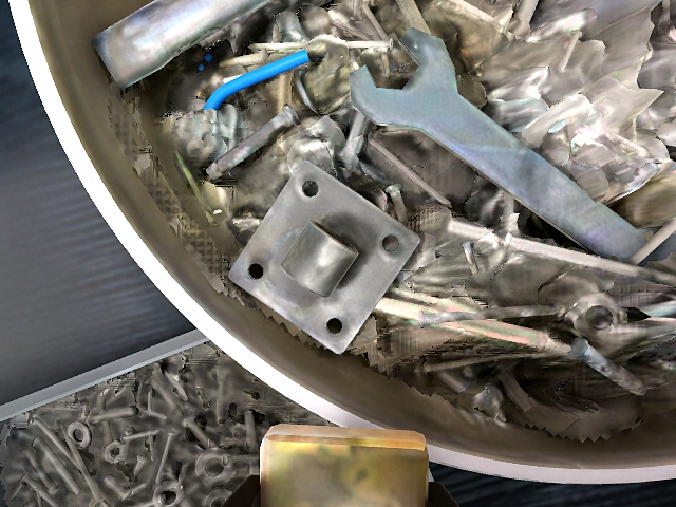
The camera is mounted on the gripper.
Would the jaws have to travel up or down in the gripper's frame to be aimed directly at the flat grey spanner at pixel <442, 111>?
In the gripper frame, pointing straight at the flat grey spanner at pixel <442, 111> requires the gripper to move up.
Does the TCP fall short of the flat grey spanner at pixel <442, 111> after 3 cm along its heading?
yep
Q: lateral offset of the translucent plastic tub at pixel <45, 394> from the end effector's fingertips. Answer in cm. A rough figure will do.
About 10 cm to the left, I think.
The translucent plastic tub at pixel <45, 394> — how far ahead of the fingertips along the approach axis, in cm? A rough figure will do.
7 cm ahead.
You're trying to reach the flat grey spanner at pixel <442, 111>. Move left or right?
I'd say right.
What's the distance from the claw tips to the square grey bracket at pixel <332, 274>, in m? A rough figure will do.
The square grey bracket at pixel <332, 274> is 0.05 m away.
